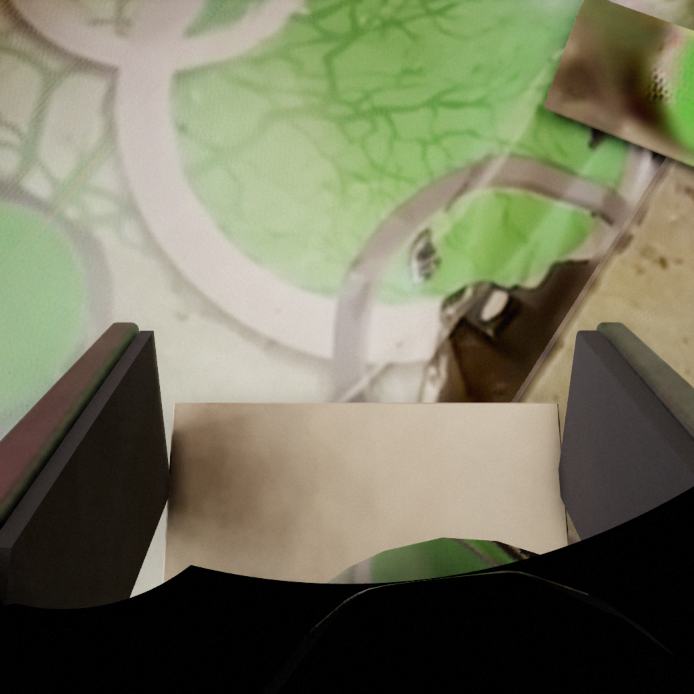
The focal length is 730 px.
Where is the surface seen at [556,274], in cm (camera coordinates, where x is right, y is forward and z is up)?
(4.9, 17.2, 1.7)

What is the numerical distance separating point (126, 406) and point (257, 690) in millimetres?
82

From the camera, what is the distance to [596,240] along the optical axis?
17.4 centimetres

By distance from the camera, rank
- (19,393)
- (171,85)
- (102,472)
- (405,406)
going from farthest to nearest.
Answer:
(171,85), (19,393), (405,406), (102,472)

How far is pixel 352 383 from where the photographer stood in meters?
0.165

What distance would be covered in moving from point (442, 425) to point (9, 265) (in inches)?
4.47

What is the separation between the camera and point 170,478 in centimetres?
11.8

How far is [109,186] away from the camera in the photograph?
0.178 meters

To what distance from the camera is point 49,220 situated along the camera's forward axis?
0.577ft

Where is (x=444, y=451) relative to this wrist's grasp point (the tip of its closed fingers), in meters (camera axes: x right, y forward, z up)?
(0.013, 0.005, -0.007)

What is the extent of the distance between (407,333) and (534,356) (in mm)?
29

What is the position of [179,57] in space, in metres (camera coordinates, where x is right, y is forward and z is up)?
(-0.043, 0.188, 0.074)

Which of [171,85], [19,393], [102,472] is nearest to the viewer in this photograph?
[102,472]

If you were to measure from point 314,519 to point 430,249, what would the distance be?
0.080 m

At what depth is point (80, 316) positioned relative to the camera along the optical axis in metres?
0.170

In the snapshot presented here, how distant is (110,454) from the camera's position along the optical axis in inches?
3.49

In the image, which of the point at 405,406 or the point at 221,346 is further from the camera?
the point at 221,346

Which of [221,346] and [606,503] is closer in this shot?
[606,503]

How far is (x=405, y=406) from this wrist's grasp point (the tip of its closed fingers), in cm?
0.9

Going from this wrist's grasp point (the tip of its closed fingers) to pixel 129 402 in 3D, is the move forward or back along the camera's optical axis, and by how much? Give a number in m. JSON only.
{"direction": "back", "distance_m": 0.018}

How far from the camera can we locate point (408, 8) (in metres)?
0.191

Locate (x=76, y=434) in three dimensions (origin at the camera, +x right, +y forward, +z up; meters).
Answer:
(-0.030, 0.080, -0.010)

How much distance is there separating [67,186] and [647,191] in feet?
0.462

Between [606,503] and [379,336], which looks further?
[379,336]

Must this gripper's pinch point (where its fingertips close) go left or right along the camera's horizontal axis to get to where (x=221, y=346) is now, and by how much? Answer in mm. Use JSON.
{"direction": "left", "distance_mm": 32}

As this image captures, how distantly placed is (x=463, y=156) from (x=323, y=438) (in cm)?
9.2

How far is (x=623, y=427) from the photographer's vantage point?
0.091m
